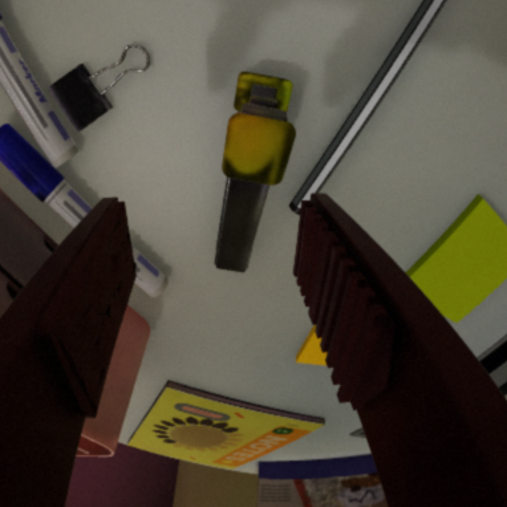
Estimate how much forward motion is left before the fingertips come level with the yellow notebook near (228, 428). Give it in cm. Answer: 10.6 cm
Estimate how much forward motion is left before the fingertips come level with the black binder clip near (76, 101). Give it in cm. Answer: 7.0 cm
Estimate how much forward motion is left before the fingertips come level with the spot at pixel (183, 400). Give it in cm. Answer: 10.2 cm
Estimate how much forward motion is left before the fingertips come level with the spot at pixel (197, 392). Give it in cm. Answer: 10.3 cm
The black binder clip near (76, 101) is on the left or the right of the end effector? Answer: Left
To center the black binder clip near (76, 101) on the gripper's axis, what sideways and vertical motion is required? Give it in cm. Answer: Left 6.0 cm, then up 3.3 cm
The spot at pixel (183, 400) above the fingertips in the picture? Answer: No
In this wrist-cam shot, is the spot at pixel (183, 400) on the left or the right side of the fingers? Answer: Left
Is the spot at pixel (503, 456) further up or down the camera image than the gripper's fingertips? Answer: Down
